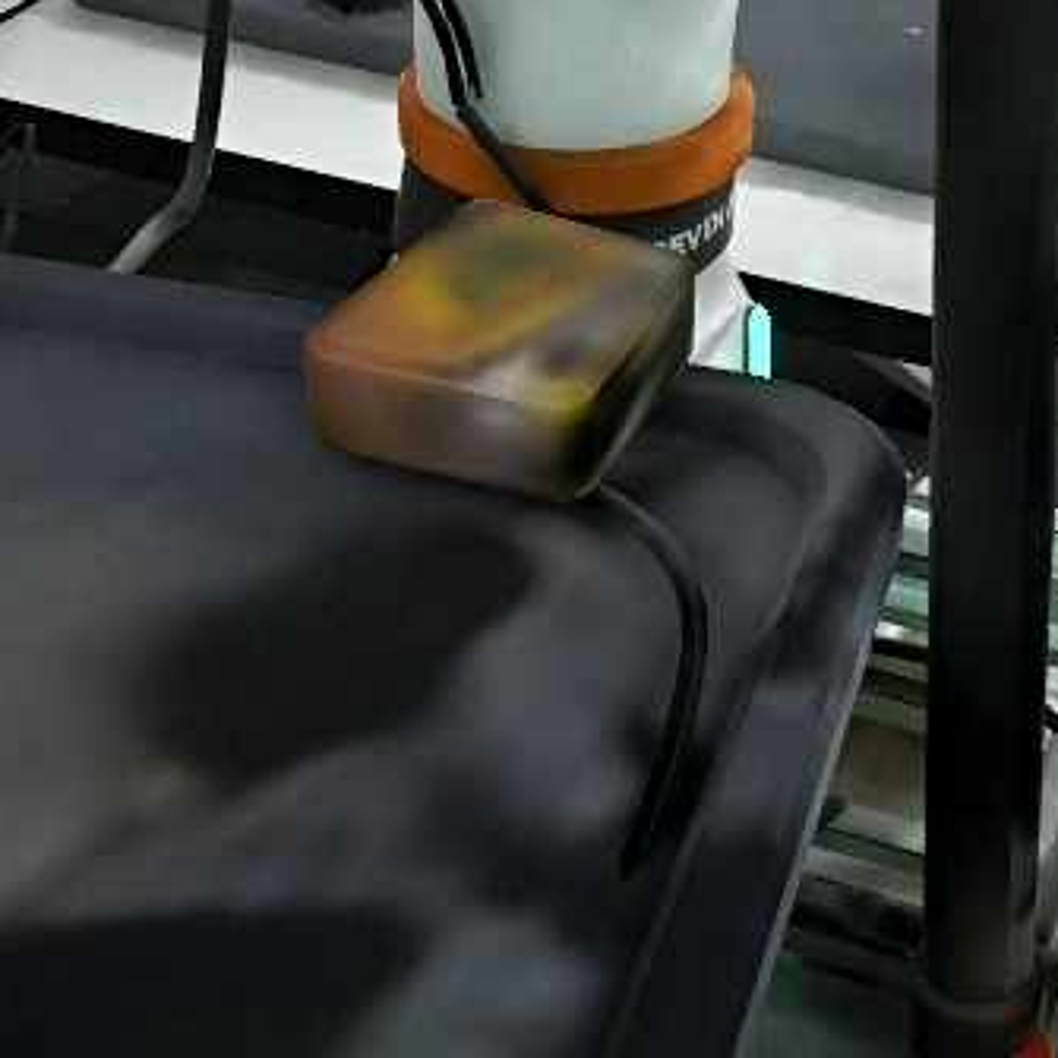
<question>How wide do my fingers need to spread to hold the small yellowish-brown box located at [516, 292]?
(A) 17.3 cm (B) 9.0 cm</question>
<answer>B</answer>
